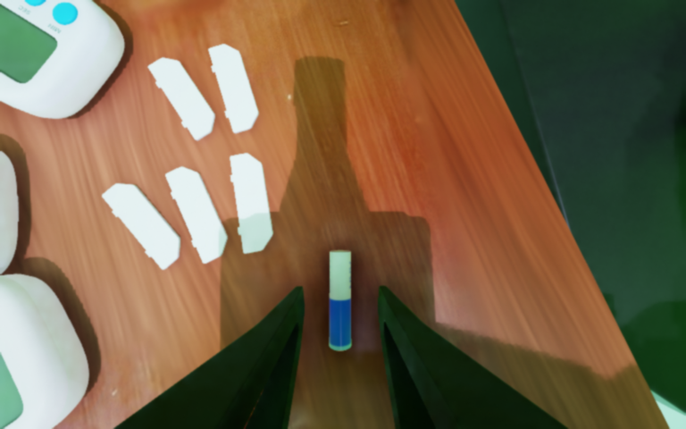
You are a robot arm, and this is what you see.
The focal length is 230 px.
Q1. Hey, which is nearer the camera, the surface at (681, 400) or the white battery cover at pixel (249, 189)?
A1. white battery cover at pixel (249, 189)

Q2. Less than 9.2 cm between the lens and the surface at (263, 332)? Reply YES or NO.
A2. YES.

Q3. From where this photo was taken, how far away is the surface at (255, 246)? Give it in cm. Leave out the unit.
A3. 11.4

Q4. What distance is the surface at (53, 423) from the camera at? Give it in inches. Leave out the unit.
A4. 3.7

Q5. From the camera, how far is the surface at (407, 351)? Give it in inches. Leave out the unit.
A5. 2.4

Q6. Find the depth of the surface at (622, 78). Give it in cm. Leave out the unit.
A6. 20.5

